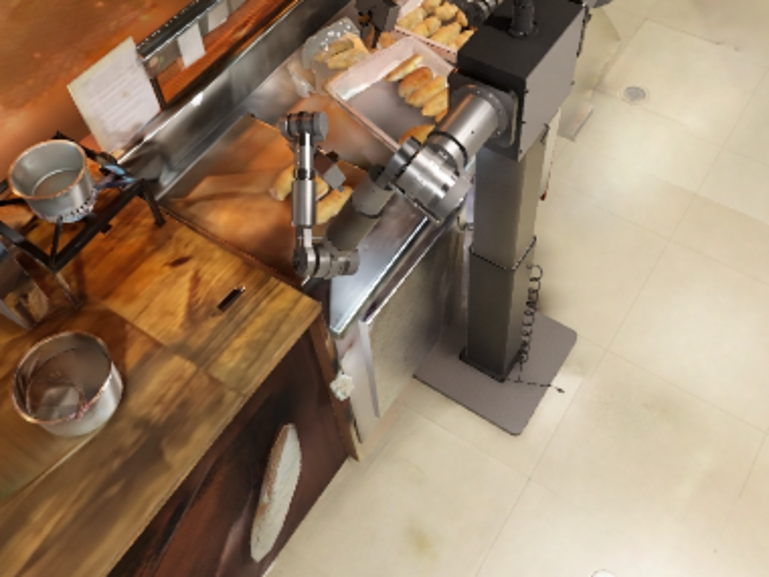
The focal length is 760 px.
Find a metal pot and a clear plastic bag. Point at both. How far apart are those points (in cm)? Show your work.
Metal pot: at (63, 162), depth ≈ 185.6 cm
Clear plastic bag: at (345, 25), depth ≈ 253.2 cm
Offset across the image ≈ 82.1 cm
Depth offset = 253.2 − 185.6 = 67.6 cm
Distance = √(offset across the image² + depth offset²) = √(82.1² + 67.6²) = 106.3 cm
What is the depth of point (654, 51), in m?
3.841
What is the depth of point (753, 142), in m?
3.455
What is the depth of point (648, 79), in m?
3.725
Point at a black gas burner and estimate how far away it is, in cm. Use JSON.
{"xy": [112, 177], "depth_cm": 189.1}
